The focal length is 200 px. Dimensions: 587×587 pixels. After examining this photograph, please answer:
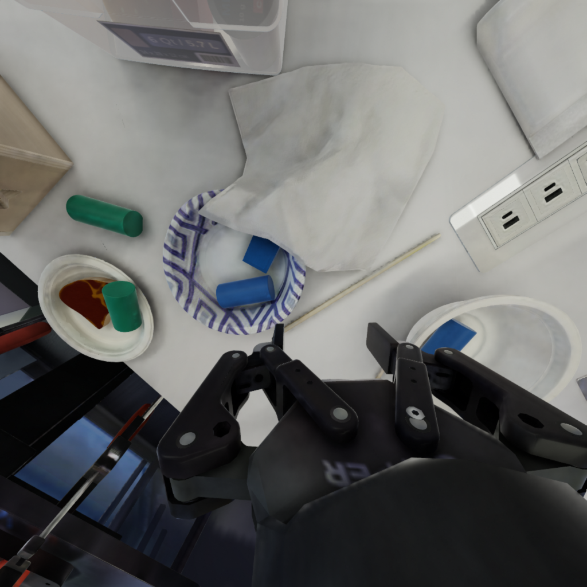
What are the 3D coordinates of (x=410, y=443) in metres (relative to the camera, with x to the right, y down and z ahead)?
(0.036, 0.046, 0.061)

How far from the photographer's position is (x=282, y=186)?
6.87 inches

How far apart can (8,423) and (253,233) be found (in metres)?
0.402

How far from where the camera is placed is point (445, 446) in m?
0.062

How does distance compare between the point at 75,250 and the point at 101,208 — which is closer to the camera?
the point at 101,208

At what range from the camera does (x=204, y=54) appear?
0.155m

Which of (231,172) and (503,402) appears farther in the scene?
(231,172)

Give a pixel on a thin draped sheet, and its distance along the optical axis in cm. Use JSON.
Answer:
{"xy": [332, 139], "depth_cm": 17.7}

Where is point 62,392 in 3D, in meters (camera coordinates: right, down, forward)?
(-0.355, 0.152, 0.309)

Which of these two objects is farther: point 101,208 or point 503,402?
point 101,208

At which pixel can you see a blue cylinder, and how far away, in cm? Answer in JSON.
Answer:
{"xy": [227, 293], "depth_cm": 22.1}

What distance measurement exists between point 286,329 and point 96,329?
0.896ft

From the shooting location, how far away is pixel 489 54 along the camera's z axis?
0.161 meters

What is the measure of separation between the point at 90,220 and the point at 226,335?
7.57 inches

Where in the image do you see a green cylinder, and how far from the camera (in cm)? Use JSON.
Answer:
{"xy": [118, 221], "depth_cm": 20.8}

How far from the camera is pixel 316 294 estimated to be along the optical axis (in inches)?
9.68

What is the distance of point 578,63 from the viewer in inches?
6.07

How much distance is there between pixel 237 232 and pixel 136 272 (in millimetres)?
145

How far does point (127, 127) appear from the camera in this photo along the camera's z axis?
20.2 centimetres

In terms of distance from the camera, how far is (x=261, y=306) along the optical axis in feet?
0.794
